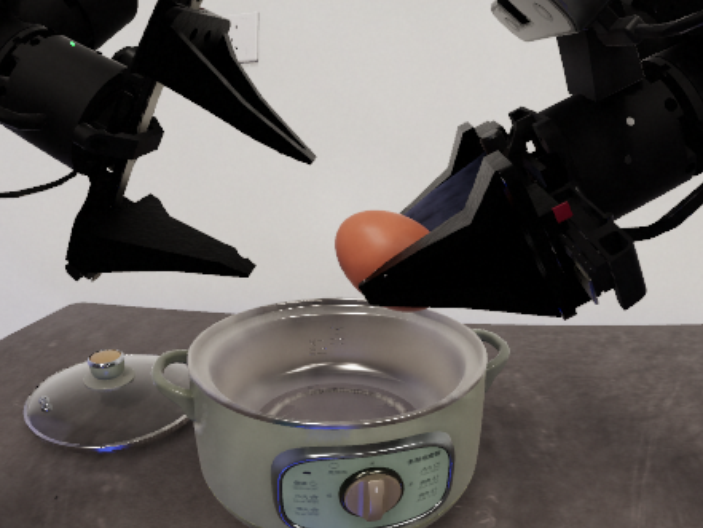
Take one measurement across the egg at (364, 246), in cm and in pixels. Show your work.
Real size ≈ 3.6 cm
Endpoints: (341, 269), (400, 213)
Size in pixels = √((400 − 341)² + (269 − 213)²) = 81 px
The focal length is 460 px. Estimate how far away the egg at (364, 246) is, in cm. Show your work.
Distance from the camera = focal length × real size ÷ size in pixels = 460 × 3.6 ÷ 81 = 20.4 cm
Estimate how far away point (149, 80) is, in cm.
18.2
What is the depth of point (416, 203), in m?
0.221
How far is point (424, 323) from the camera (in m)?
0.435
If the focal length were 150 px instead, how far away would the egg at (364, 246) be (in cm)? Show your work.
Distance from the camera = focal length × real size ÷ size in pixels = 150 × 3.6 ÷ 81 = 6.7 cm
